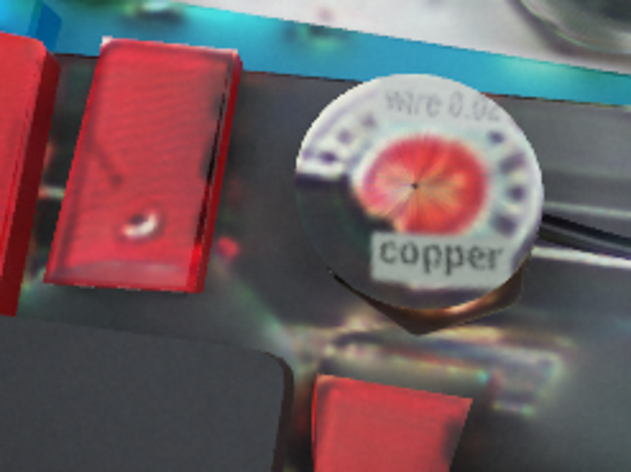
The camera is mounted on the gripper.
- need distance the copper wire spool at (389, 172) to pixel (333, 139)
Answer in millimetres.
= 8
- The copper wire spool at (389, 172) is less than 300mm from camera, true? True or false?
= true
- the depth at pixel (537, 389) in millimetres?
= 134
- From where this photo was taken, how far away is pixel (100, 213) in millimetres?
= 140
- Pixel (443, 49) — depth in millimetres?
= 157
